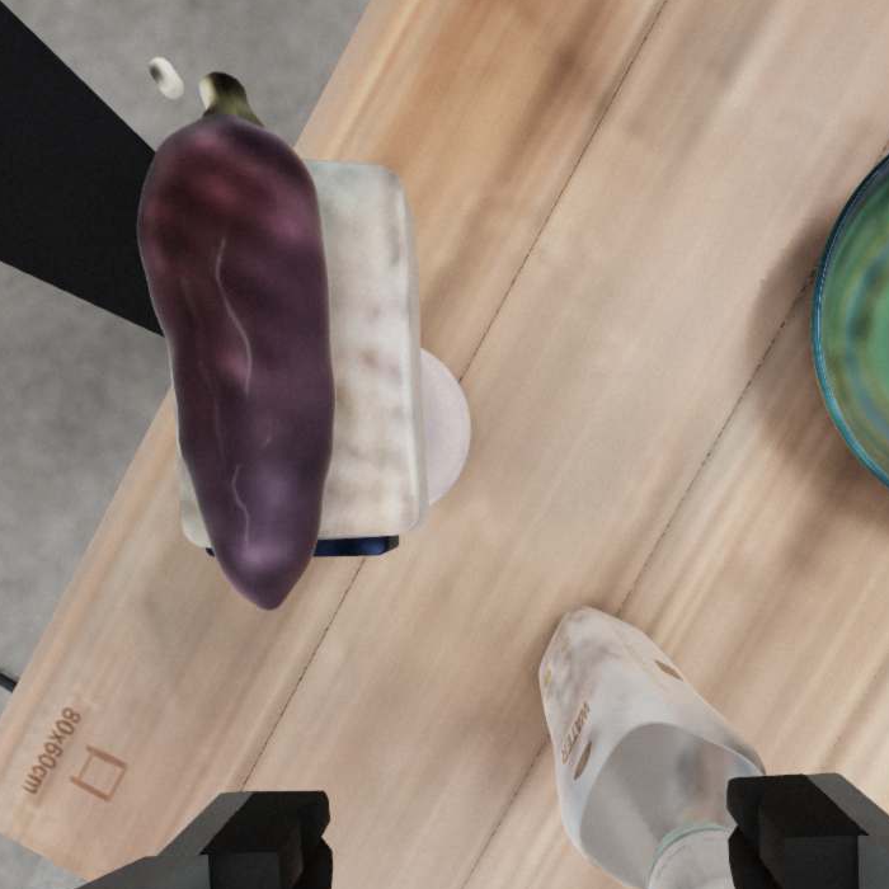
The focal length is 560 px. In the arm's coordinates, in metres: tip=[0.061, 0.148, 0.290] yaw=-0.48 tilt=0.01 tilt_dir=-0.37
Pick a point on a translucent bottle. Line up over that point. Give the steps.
Translucent bottle: pixel (603, 700)
Going straight down, the gripper lands at: (514, 580)
Offset right in the image ≈ 0.029 m
Offset up in the image ≈ -0.022 m
Image right, in the arm's axes = (cos(yaw), sin(yaw)) = (cos(-0.48), sin(-0.48)) = (0.887, -0.462)
Image up, in the arm's axes = (-sin(yaw), cos(yaw)) = (0.462, 0.887)
Move = offset right × image right + offset up × image up = 0.029 × (0.887, -0.462) + (-0.022) × (0.462, 0.887) = (0.016, -0.033) m
Goal = tip + move = (0.061, 0.148) + (0.016, -0.033) = (0.077, 0.115) m
Length of the move = √(0.016² + (-0.033)²) = 0.037 m
Lined up already (within 0.02 m)? 0.037 ≥ 0.02, so no
